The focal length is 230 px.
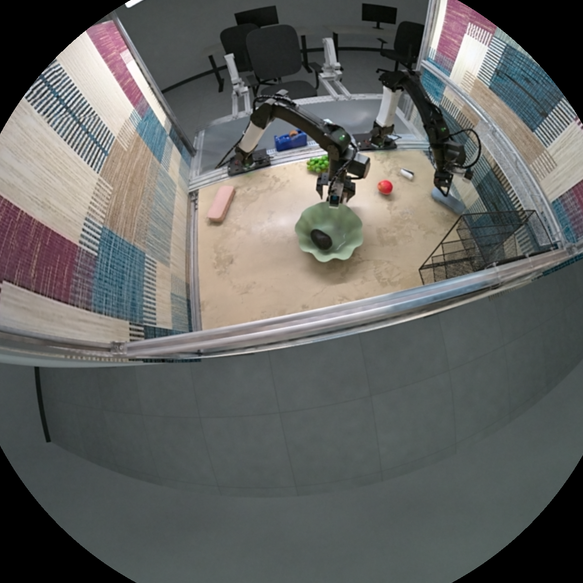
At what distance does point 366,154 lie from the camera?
0.87 m

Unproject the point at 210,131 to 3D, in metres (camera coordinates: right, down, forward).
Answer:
(-0.474, -0.932, 1.052)

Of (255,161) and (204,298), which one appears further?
(255,161)

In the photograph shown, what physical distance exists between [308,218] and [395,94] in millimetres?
600

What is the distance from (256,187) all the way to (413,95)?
71.2 cm

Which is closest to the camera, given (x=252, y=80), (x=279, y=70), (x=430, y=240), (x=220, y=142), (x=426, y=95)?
(x=426, y=95)

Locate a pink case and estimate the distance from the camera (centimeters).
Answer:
(224,198), 85.4 centimeters

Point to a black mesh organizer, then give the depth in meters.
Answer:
(508, 260), 0.331 meters

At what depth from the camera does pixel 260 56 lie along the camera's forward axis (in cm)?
124.1

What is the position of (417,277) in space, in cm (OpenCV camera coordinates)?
(43.6, -4.7, 71.3)

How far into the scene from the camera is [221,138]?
1016mm

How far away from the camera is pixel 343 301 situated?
726 mm

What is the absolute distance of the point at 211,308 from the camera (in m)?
0.78

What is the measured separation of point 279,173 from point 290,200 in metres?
0.16

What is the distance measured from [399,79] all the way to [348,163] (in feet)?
1.31

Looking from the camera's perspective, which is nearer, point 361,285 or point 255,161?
point 361,285

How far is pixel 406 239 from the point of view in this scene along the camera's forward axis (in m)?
0.75

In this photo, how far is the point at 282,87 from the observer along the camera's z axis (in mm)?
1541

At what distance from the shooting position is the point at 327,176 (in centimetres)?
71.5

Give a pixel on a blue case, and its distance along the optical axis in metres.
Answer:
(445,201), 0.738 metres
